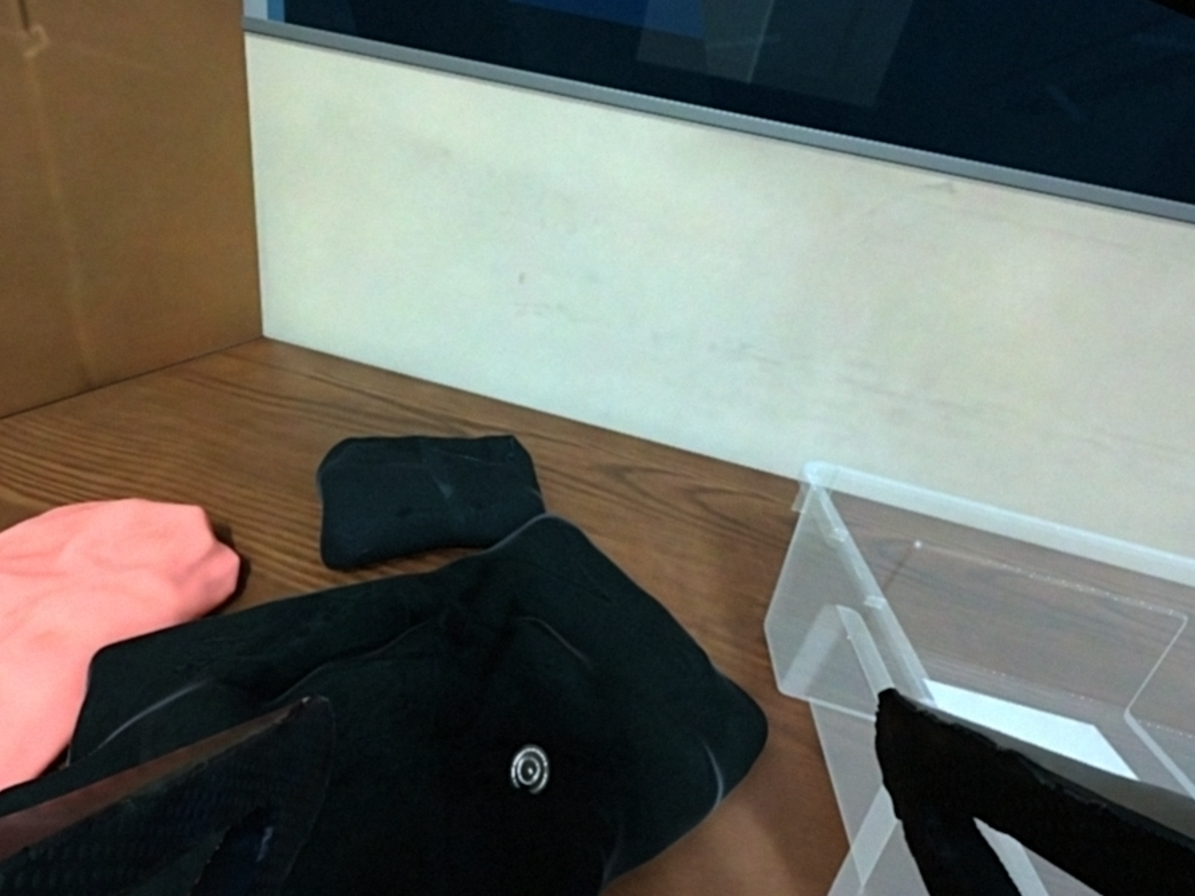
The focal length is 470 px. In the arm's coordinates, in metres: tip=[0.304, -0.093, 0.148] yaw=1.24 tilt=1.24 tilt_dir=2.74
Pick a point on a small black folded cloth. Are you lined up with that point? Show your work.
Small black folded cloth: pixel (355, 486)
Spot straight below the gripper: below the image
Error right in the image ~ -0.146 m
Error up in the image ~ 0.240 m
Image right, in the arm's axes = (cos(yaw), sin(yaw)) = (cos(1.24), sin(1.24)) = (0.325, 0.946)
Image up, in the arm's axes = (-sin(yaw), cos(yaw)) = (-0.946, 0.325)
Move = error right * image right + error up * image up = -0.146 * (0.325, 0.946) + 0.240 * (-0.946, 0.325) = (-0.274, -0.060) m
Target = tip + move = (0.304, -0.093) + (-0.274, -0.060) = (0.030, -0.153) m
Length of the move = sqrt((-0.274)**2 + (-0.060)**2) = 0.280 m
Lined up (within 0.02 m)? 0.280 >= 0.02, so no
